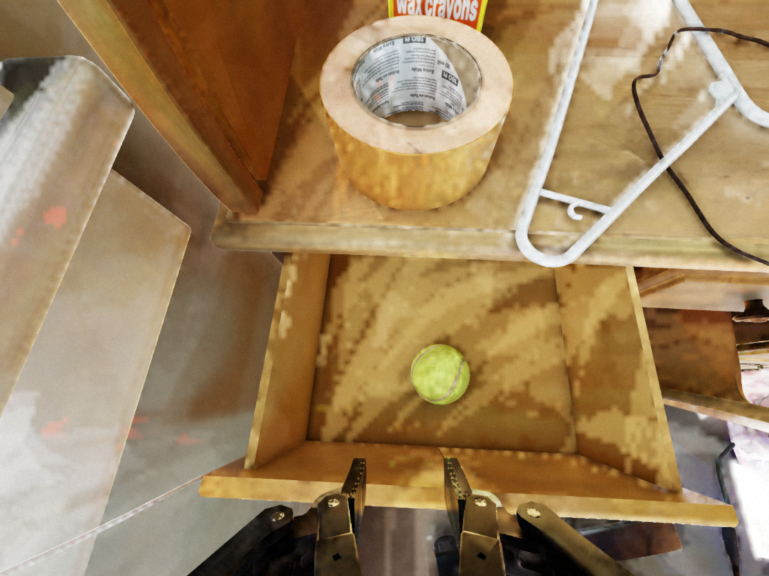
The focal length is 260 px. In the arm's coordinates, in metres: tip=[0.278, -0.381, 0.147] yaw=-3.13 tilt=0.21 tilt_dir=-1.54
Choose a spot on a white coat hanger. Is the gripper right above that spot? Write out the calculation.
White coat hanger: pixel (721, 92)
Spot straight below the gripper: (405, 429)
Offset right in the picture ≈ 0.256 m
Offset up in the picture ≈ 0.273 m
Picture right, in the arm's axes = (cos(yaw), sin(yaw)) = (cos(-3.13), sin(-3.13)) = (-1.000, -0.012)
Picture up, in the arm's axes = (-sin(yaw), cos(yaw)) = (0.012, -1.000)
Move = offset right × picture right + offset up × picture up = 0.256 × (-1.000, -0.012) + 0.273 × (0.012, -1.000) = (-0.253, -0.276) m
Goal = tip + move = (0.278, -0.381) + (-0.253, -0.276) = (0.025, -0.657) m
Length of the move = √((-0.253)² + (-0.276)²) = 0.374 m
Lined up (within 0.02 m)? 0.374 ≥ 0.02, so no
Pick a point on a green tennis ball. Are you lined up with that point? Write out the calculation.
Green tennis ball: pixel (435, 378)
Spot straight below the gripper: (405, 429)
Offset right in the picture ≈ 0.030 m
Offset up in the picture ≈ 0.055 m
Picture right, in the arm's axes = (cos(yaw), sin(yaw)) = (cos(-3.13), sin(-3.13)) = (-1.000, -0.012)
Picture up, in the arm's axes = (-sin(yaw), cos(yaw)) = (0.012, -1.000)
Move = offset right × picture right + offset up × picture up = 0.030 × (-1.000, -0.012) + 0.055 × (0.012, -1.000) = (-0.029, -0.055) m
Goal = tip + move = (0.278, -0.381) + (-0.029, -0.055) = (0.249, -0.436) m
Length of the move = √((-0.029)² + (-0.055)²) = 0.062 m
Lined up (within 0.02 m)? 0.062 ≥ 0.02, so no
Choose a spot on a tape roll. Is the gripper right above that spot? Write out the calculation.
Tape roll: pixel (371, 72)
Spot straight below the gripper: (405, 429)
Offset right in the picture ≈ -0.021 m
Offset up in the picture ≈ 0.250 m
Picture right, in the arm's axes = (cos(yaw), sin(yaw)) = (cos(-3.13), sin(-3.13)) = (-1.000, -0.012)
Picture up, in the arm's axes = (-sin(yaw), cos(yaw)) = (0.012, -1.000)
Move = offset right × picture right + offset up × picture up = -0.021 × (-1.000, -0.012) + 0.250 × (0.012, -1.000) = (0.024, -0.250) m
Goal = tip + move = (0.278, -0.381) + (0.024, -0.250) = (0.302, -0.631) m
Length of the move = √(0.024² + (-0.250)²) = 0.251 m
Lined up (within 0.02 m)? 0.251 ≥ 0.02, so no
